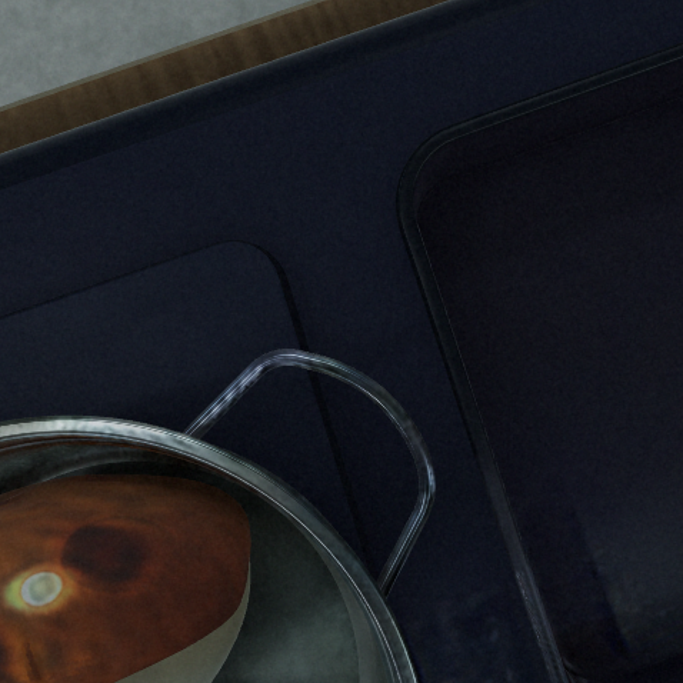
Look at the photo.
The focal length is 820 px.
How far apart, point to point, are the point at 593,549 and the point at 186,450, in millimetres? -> 112 millimetres
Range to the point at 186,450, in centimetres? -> 11.6 centimetres
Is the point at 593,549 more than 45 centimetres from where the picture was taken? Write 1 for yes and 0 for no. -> 0
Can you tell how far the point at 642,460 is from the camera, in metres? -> 0.186 metres
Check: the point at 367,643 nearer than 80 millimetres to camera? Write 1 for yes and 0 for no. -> 0
